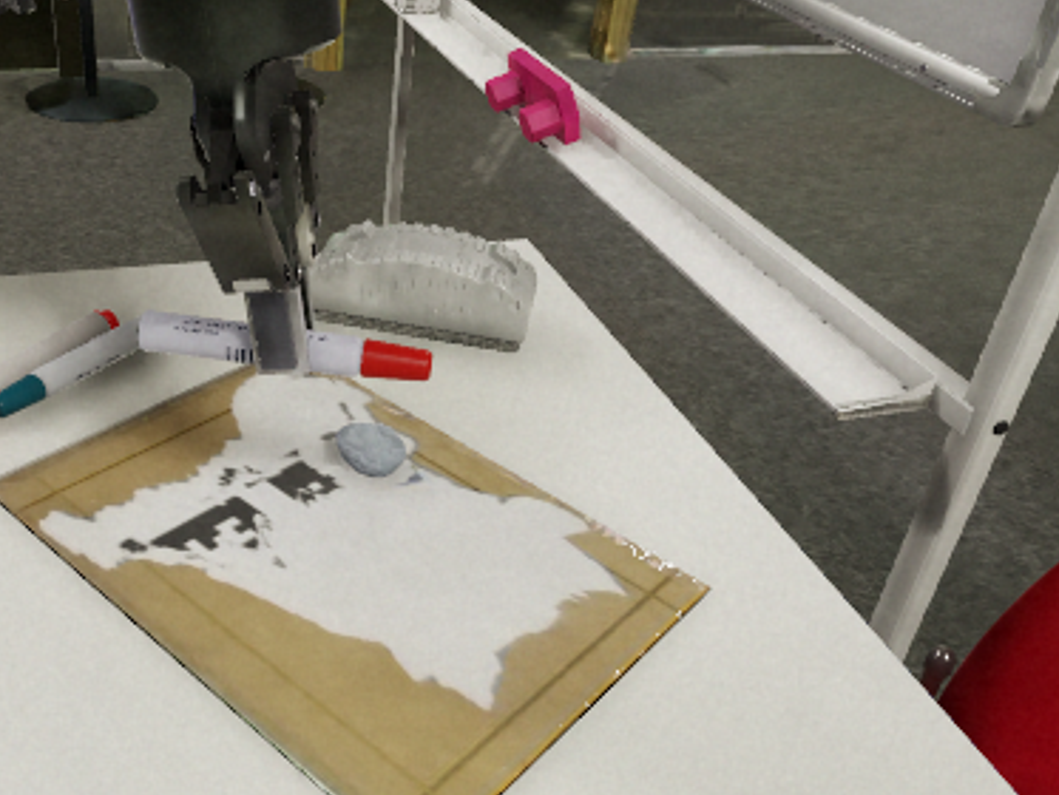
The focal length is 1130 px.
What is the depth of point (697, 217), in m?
1.062
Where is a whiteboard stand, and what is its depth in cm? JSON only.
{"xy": [895, 379], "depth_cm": 83.5}
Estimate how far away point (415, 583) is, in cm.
51.7
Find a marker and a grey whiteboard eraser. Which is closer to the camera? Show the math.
Marker: at (200, 339), depth ≈ 46.3 cm
Grey whiteboard eraser: at (407, 265), depth ≈ 67.9 cm
Comparison: 46.3 < 67.9
Closer to the camera: marker
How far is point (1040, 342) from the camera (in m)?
0.729
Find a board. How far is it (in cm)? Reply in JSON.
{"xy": [288, 583], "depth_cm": 51.1}
